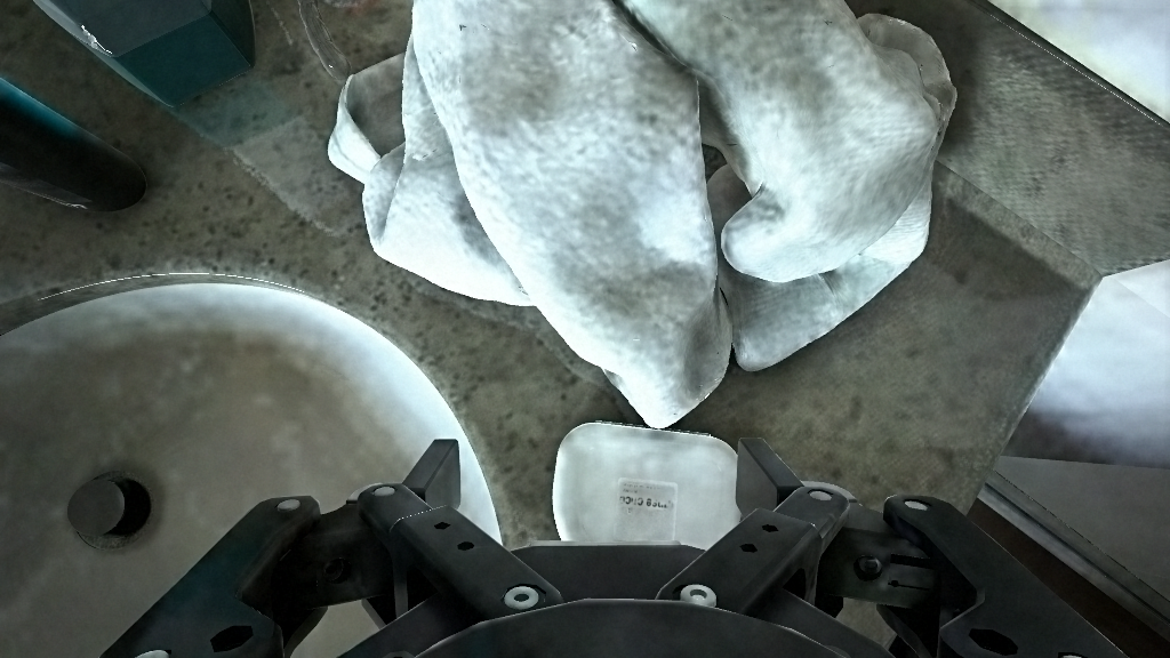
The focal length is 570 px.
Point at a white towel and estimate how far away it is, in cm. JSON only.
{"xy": [819, 105], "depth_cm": 18.3}
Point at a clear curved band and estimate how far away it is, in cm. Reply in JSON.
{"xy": [317, 33], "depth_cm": 27.8}
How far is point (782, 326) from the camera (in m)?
0.26
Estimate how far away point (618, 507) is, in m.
0.23
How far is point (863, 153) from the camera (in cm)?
18.6
